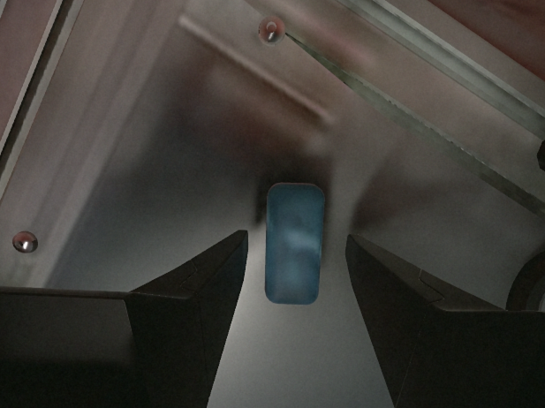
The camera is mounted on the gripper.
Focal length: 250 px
| the point at x=369, y=34 depth from viewpoint | 4 inches |
| sensor-to-blue rounded block at x=297, y=257 distance | 4 inches |
| the point at x=269, y=200 distance from viewpoint | 4 inches |
| the point at x=471, y=56 range from camera | 4 inches |
| the point at x=351, y=48 depth value | 4 inches |
| distance from camera to the point at x=338, y=85 | 4 inches |
